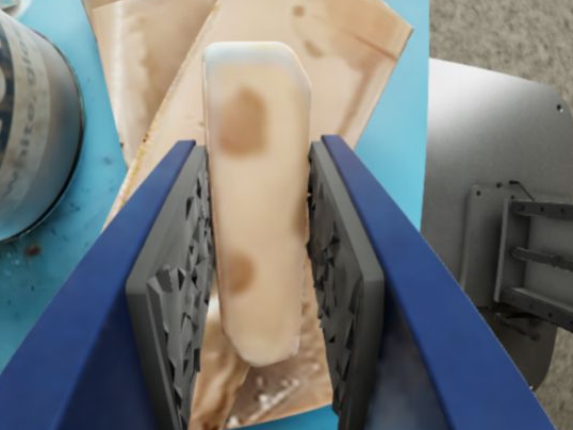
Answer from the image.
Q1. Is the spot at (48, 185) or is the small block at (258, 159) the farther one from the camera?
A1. The spot at (48, 185).

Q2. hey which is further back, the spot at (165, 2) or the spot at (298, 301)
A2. The spot at (165, 2).

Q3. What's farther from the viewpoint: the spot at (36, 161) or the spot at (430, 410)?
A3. The spot at (36, 161).

